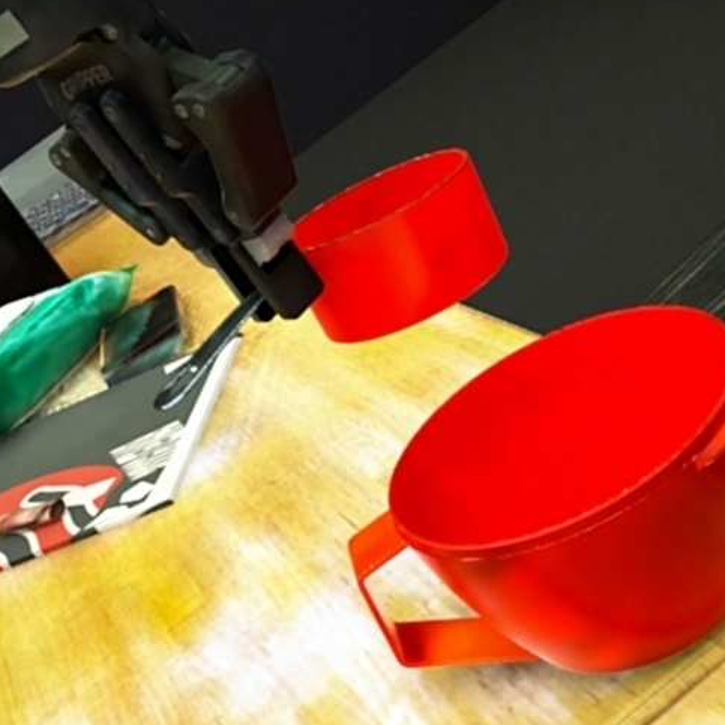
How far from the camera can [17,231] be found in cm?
133.9

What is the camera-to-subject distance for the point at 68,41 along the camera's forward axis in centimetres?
46.0

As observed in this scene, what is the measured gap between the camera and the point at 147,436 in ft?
2.989

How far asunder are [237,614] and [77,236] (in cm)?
101.0

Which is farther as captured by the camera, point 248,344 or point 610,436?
point 248,344

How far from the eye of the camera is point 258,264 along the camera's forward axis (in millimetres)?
517

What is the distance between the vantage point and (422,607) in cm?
57.5

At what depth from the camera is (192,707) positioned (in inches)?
23.73

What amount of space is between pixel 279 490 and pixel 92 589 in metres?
0.123

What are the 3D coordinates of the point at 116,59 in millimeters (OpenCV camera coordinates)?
(-82, -101, 471)

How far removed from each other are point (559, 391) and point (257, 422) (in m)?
0.334

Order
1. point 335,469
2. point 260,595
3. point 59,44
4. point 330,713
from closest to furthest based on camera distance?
1. point 59,44
2. point 330,713
3. point 260,595
4. point 335,469

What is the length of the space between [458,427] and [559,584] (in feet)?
0.390

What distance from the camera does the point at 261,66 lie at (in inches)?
18.12

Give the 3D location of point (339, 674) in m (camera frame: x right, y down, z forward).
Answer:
(-0.010, 0.132, 0.564)

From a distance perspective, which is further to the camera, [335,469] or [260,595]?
[335,469]

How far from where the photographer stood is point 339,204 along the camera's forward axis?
23.89 inches
